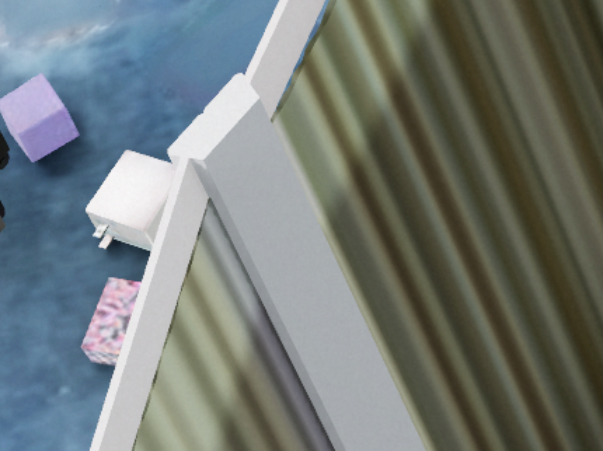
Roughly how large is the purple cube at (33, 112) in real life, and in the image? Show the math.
True size ~ 4.9 cm
Opposite edges: (18, 87), (55, 149)
Size in pixels = sqrt((55 - 18)**2 + (149 - 87)**2) = 72 px
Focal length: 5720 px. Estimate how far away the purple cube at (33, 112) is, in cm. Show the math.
Depth = focal length * true size / size in pixels = 5720 * 4.9 / 72 = 389.3 cm
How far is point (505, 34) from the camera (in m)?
2.695
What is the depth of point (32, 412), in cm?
371.4
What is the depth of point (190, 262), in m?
2.468
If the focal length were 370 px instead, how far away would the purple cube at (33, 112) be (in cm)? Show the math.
Depth = focal length * true size / size in pixels = 370 * 4.9 / 72 = 25.2 cm
